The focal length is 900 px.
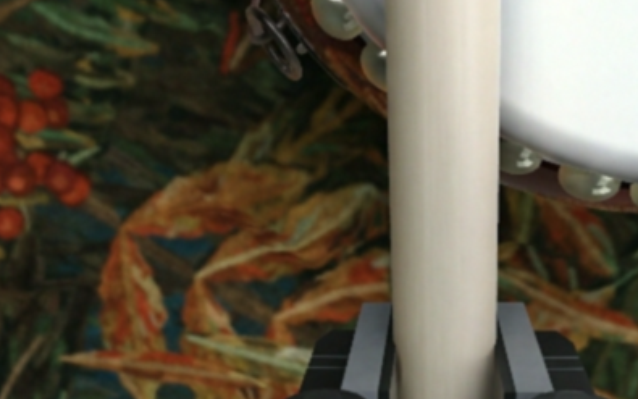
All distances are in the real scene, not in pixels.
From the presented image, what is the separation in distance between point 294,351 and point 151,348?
0.044 m

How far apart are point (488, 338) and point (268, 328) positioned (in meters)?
0.149

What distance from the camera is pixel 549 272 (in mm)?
259

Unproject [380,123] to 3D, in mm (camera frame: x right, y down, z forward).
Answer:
(17, -22, 255)

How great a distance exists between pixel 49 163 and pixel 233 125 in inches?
2.21

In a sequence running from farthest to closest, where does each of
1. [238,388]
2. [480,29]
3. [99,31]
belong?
[238,388], [99,31], [480,29]

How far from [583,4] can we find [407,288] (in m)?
0.050

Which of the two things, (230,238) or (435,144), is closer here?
(435,144)

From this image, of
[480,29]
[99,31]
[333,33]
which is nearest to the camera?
[480,29]

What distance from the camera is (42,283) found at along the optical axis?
278 mm

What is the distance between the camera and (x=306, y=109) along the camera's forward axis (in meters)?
0.257

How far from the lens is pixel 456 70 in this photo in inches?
4.69

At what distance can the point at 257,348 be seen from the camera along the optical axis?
0.275 m

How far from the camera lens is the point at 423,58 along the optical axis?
0.392 feet

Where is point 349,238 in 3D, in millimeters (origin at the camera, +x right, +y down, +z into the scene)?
(9, 11, 265)

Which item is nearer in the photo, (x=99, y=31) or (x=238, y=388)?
(x=99, y=31)

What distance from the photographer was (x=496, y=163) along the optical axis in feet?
0.416

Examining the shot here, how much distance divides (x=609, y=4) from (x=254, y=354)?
0.174 meters

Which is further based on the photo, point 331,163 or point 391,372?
point 331,163

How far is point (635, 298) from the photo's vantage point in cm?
25.8

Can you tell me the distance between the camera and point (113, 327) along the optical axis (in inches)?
10.99

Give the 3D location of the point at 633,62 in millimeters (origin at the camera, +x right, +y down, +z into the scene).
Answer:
(48, -21, 133)

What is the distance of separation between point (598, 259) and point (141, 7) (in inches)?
5.85
